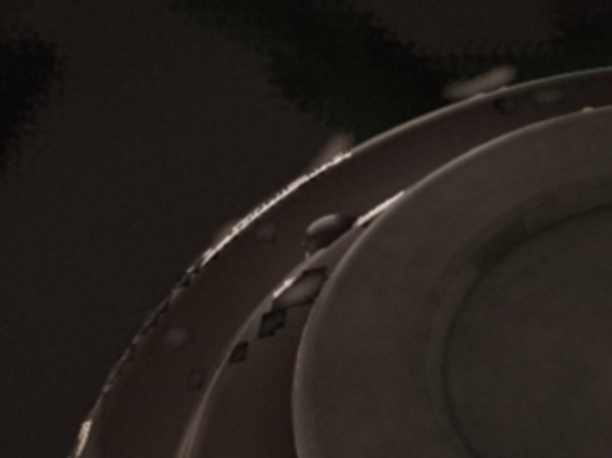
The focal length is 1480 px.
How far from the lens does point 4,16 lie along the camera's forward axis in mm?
286

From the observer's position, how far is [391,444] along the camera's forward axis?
16.0 centimetres

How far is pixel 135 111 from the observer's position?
25.7 cm

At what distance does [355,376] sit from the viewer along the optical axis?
16.8 centimetres

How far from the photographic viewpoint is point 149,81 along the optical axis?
0.860ft

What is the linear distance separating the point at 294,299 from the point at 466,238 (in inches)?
1.39

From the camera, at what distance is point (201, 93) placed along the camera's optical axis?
25.6cm

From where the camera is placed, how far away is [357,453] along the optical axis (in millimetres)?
160

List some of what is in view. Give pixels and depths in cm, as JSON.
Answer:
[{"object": "black burner cap", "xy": [550, 412], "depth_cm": 16.1}]

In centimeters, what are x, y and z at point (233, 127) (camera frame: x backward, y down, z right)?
(-24.8, -1.7, -1.2)

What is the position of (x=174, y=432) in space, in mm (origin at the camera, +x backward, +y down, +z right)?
(-201, 28, -18)

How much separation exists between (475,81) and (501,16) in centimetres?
1.7

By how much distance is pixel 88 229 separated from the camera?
23.8 cm
